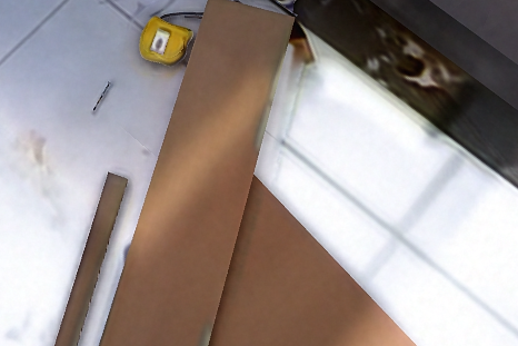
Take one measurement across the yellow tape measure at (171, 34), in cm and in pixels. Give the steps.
Real size ~ 6.9 cm
Endpoints: (146, 24), (188, 42)
Size in the image = sqrt((188 - 146)**2 + (42 - 24)**2) = 46 px
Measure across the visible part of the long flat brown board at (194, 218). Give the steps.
Real size ~ 13.4 cm
Endpoints: (143, 203), (237, 232)
Size in the image = sqrt((237 - 143)**2 + (232 - 203)**2) = 98 px
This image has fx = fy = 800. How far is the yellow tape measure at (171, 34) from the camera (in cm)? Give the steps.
Distance = focal length * real size / size in the image = 800 * 6.9 / 46 = 120.0 cm
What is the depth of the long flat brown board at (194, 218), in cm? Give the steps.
Distance = focal length * real size / size in the image = 800 * 13.4 / 98 = 109.4 cm
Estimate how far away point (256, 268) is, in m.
1.082
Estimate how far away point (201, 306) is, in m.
1.042
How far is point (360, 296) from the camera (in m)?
1.069
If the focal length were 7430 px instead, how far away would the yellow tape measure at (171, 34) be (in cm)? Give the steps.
Distance = focal length * real size / size in the image = 7430 * 6.9 / 46 = 1114.5 cm
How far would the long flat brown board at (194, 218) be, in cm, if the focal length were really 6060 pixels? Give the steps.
Distance = focal length * real size / size in the image = 6060 * 13.4 / 98 = 828.6 cm
